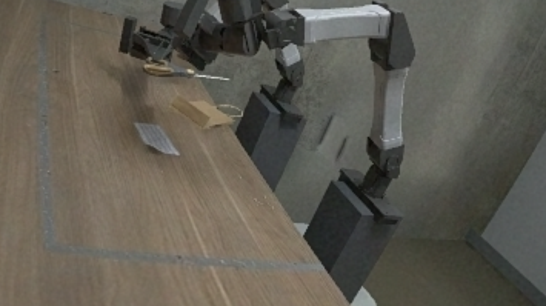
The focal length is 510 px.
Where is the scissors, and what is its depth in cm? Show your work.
Location: (163, 69)
Edges: (143, 65), (225, 81)
Span in the image = √((225 - 143)² + (81 - 65)²) = 84 px
True span ≈ 18.8 cm
Distance = focal length × true span / span in the image = 510 × 18.8 / 84 = 114.1 cm
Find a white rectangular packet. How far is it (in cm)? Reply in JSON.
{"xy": [149, 136], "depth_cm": 101.2}
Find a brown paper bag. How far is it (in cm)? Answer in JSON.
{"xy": [203, 117], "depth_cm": 117.3}
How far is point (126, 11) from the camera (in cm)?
169.7
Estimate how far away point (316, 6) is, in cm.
205.4
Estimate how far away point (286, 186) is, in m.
2.46
